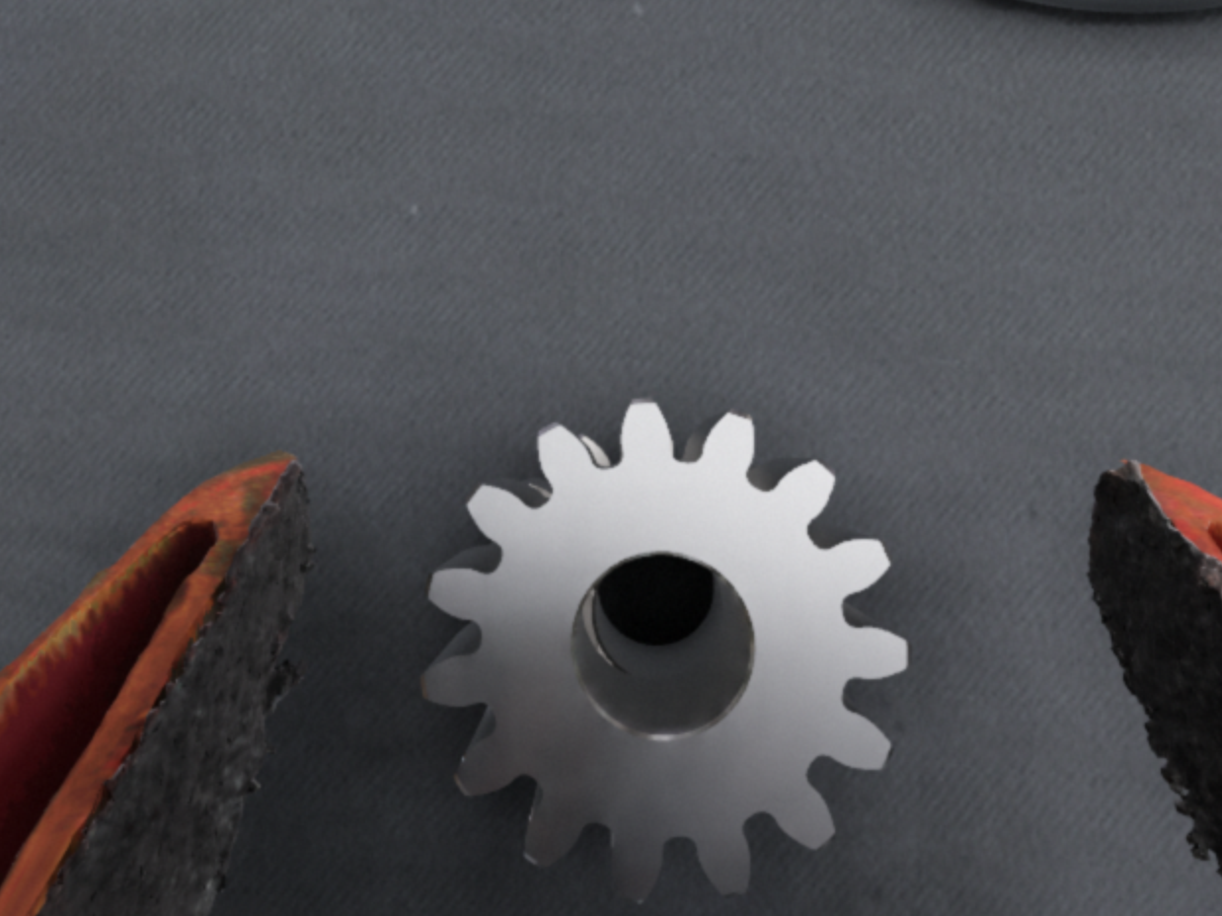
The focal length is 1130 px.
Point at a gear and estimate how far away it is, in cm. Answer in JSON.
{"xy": [766, 697], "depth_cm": 9.6}
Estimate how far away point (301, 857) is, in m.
0.145
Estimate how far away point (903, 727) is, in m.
0.144
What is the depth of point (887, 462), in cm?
14.8
